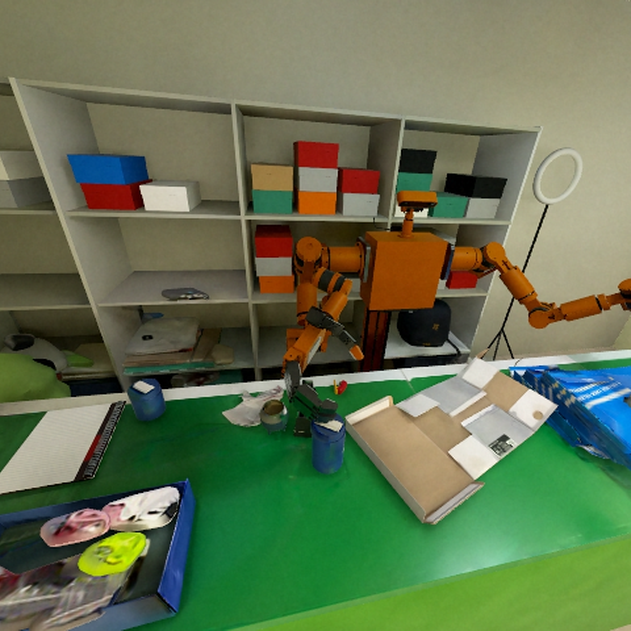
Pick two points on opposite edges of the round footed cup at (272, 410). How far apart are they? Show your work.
True span ≈ 9.1 cm
Edges: (270, 399), (278, 431)
Span in the image = √((278 − 270)² + (431 − 399)²) = 33 px
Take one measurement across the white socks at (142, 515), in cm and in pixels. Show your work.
True span ≈ 6.5 cm
Edges: (138, 494), (146, 529)
Span in the image = √((146 − 138)² + (529 − 494)²) = 36 px
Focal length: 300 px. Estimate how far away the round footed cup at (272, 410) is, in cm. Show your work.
Distance = focal length × true span ÷ span in the image = 300 × 9.1 ÷ 33 = 82.7 cm
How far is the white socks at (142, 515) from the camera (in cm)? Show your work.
Distance = focal length × true span ÷ span in the image = 300 × 6.5 ÷ 36 = 54.2 cm
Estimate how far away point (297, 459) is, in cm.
80.8
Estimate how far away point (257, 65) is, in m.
1.607
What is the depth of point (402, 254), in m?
1.186
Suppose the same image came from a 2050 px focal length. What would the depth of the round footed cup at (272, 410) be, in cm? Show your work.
Distance = focal length × true span ÷ span in the image = 2050 × 9.1 ÷ 33 = 565.3 cm
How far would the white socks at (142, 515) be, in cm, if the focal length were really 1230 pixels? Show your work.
Distance = focal length × true span ÷ span in the image = 1230 × 6.5 ÷ 36 = 222.1 cm
